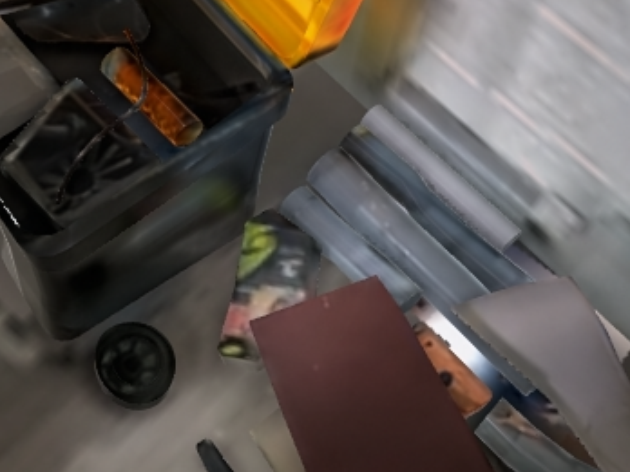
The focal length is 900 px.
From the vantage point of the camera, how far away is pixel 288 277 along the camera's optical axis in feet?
1.961

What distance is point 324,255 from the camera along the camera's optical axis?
622 millimetres

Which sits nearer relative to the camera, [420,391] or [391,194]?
[420,391]

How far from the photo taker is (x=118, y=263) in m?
0.526

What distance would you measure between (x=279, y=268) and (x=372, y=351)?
82 millimetres

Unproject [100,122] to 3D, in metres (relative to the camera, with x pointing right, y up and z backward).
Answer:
(-0.126, 0.067, -0.521)

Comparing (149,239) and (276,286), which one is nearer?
(149,239)

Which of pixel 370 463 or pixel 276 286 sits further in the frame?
pixel 276 286

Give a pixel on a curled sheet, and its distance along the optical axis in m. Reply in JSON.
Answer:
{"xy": [542, 311], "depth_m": 0.590}

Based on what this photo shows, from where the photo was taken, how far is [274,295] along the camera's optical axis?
591 mm

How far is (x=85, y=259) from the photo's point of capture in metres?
0.481

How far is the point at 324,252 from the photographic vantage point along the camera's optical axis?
618 mm

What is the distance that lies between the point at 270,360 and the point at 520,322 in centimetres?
15.8

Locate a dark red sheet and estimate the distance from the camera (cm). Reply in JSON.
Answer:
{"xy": [337, 349], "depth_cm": 57.5}

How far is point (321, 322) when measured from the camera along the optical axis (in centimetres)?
58.0

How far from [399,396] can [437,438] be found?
3.4 cm

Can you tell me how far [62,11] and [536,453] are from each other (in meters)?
0.402

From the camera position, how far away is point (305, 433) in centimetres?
55.7

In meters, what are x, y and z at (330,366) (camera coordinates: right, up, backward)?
(0.009, -0.082, -0.572)
